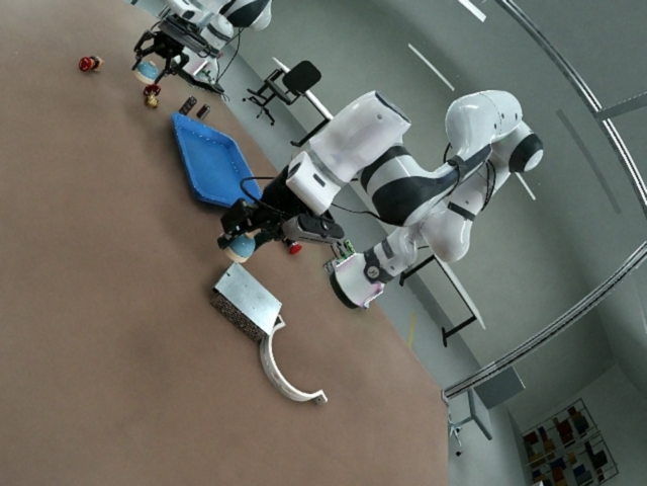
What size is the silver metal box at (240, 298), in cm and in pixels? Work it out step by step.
True span ~ 13.0 cm
Endpoints: (219, 278), (272, 328)
Apparent span = sqrt((272 - 219)**2 + (328 - 278)**2) = 73 px
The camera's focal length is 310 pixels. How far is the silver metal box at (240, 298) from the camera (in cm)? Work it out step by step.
Distance = focal length * true span / apparent span = 310 * 13.0 / 73 = 55.2 cm
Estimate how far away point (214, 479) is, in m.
0.303
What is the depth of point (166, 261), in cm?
48.4
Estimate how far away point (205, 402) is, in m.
0.379
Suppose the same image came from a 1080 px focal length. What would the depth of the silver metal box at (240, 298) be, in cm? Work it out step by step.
Distance = focal length * true span / apparent span = 1080 * 13.0 / 73 = 192.3 cm
